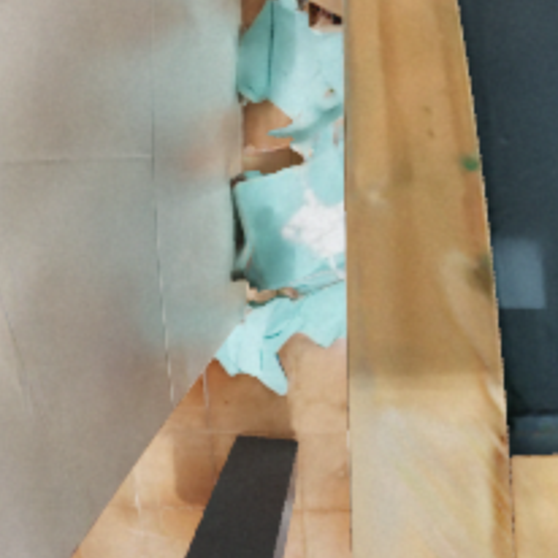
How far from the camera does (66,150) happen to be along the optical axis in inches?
21.31

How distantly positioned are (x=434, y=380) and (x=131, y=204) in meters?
0.605

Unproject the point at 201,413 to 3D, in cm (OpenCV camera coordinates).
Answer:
(-17.6, 29.6, 144.5)

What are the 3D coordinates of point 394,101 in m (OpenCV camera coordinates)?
(0.030, -0.048, 0.172)

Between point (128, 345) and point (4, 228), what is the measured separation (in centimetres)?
27.0

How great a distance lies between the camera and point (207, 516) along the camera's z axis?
3.593ft

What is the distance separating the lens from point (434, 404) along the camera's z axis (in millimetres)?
138

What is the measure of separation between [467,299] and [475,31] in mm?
119

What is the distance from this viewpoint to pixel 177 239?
87.8cm

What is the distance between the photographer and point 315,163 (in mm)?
1142

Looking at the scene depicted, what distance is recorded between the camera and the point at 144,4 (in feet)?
2.361

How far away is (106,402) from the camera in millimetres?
618

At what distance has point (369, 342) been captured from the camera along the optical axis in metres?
0.145

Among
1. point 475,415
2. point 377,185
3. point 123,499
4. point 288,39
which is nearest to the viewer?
point 475,415

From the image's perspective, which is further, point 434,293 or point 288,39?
point 288,39

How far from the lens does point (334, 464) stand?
1428 millimetres

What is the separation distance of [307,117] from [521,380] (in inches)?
45.14

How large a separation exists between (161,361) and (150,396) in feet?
0.194

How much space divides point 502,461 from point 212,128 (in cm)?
100.1

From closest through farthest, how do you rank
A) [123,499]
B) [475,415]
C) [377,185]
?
[475,415] → [377,185] → [123,499]

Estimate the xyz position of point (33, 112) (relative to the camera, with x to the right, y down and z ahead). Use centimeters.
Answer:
(-19.1, -13.2, 48.1)
